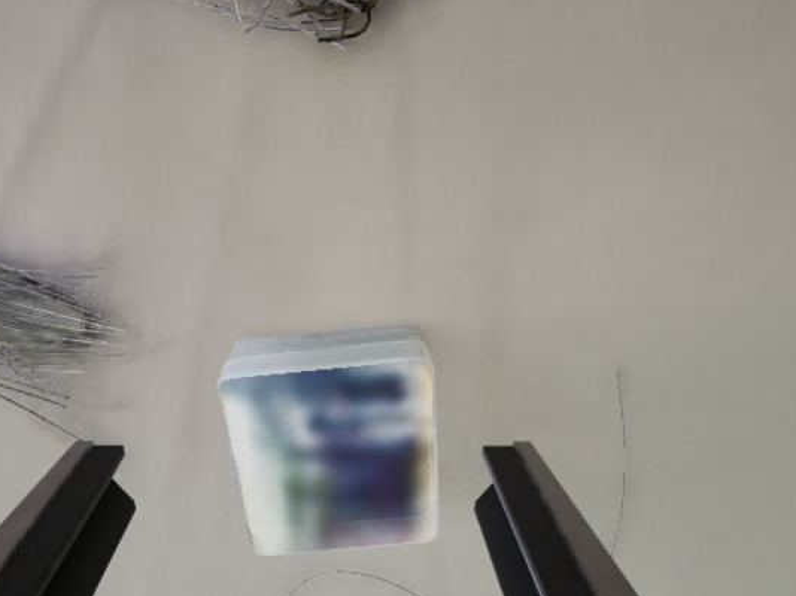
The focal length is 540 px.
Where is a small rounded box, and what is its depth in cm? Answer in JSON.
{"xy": [310, 487], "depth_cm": 18.5}
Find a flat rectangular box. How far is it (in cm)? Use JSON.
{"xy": [242, 344], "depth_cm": 18.5}
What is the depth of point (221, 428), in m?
0.211
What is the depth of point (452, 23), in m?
0.153
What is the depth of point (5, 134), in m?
0.166
